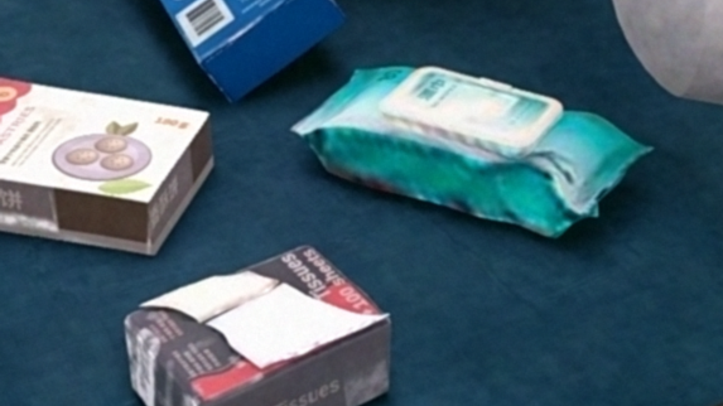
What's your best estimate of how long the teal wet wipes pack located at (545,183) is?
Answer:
I'd say 203 mm.
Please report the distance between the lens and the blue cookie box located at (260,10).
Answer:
About 1167 mm.
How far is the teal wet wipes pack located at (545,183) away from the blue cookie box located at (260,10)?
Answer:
243 mm
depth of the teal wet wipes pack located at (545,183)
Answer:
It's roughly 1058 mm from the lens.
